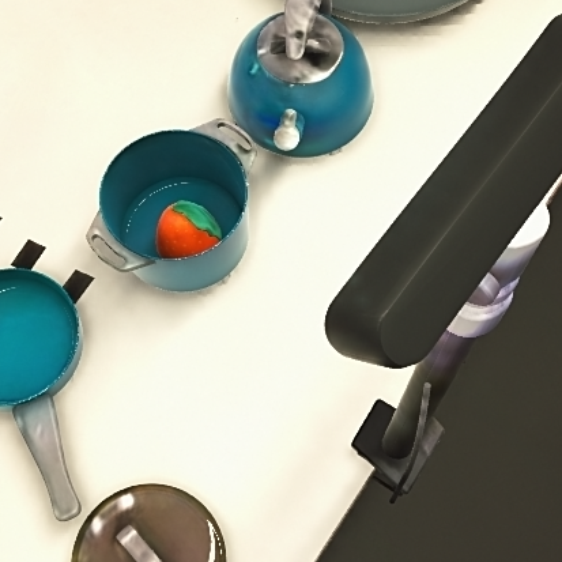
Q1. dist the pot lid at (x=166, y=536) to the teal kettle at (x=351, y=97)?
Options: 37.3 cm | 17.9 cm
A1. 37.3 cm

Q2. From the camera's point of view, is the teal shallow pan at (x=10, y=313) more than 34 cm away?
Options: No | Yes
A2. Yes

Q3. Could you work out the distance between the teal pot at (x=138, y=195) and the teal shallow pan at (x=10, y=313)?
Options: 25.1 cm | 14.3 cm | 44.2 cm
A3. 14.3 cm

